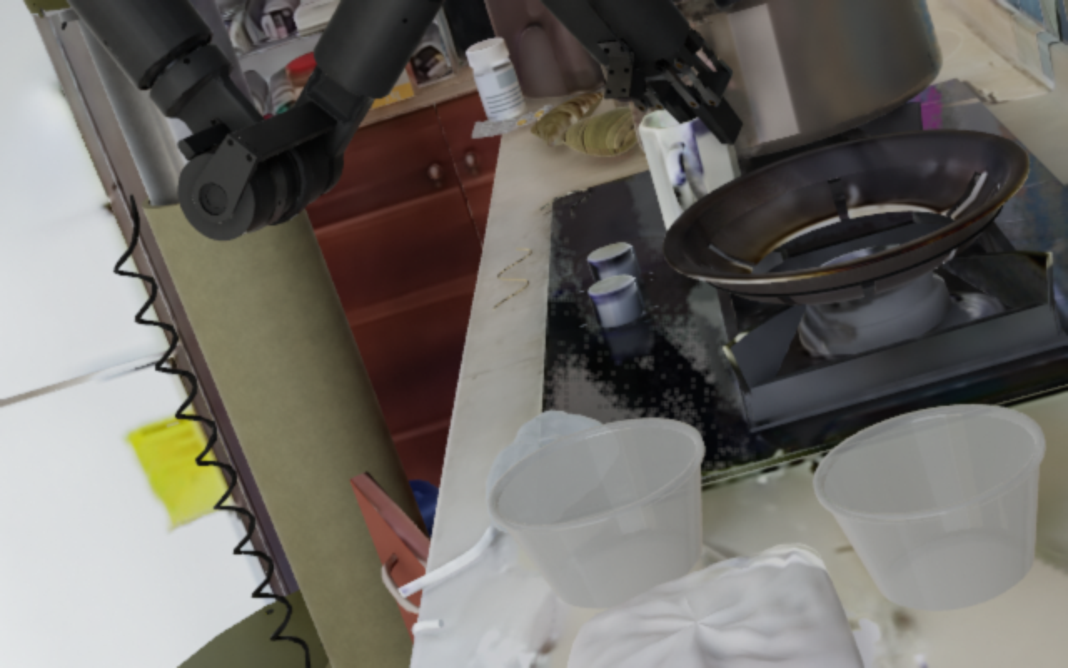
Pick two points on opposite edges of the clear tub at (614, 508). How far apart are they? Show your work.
Real span ≈ 11.2 cm
Opposite edges: (522, 550), (700, 473)
Span in pixels = √((700 − 522)² + (550 − 473)²) = 194 px
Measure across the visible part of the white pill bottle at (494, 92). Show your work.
Real span ≈ 5.4 cm
Opposite edges: (480, 98), (518, 85)
Span in pixels = √((518 − 480)² + (98 − 85)²) = 40 px
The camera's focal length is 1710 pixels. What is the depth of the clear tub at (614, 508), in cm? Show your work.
Depth = focal length × real span / span in pixels = 1710 × 11.2 / 194 = 98.7 cm
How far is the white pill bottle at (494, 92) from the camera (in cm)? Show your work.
Depth = focal length × real span / span in pixels = 1710 × 5.4 / 40 = 230.8 cm
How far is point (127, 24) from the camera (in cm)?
126.3
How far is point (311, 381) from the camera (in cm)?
178.9
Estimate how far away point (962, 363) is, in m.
1.13
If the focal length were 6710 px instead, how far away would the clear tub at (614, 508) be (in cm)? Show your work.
Depth = focal length × real span / span in pixels = 6710 × 11.2 / 194 = 387.4 cm
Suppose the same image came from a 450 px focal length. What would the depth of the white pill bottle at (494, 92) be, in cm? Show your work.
Depth = focal length × real span / span in pixels = 450 × 5.4 / 40 = 60.8 cm
